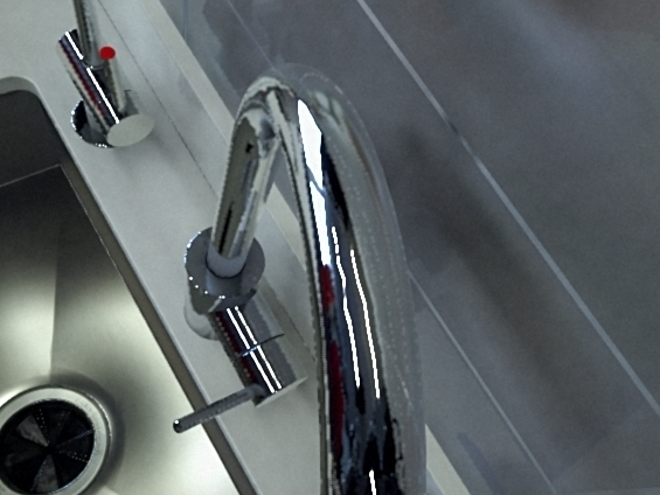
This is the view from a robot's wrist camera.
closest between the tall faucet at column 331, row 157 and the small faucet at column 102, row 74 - The tall faucet.
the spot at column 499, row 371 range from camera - 30 centimetres.
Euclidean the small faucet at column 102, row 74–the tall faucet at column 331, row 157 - 39 centimetres.
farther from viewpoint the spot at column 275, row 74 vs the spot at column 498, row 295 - The spot at column 498, row 295.
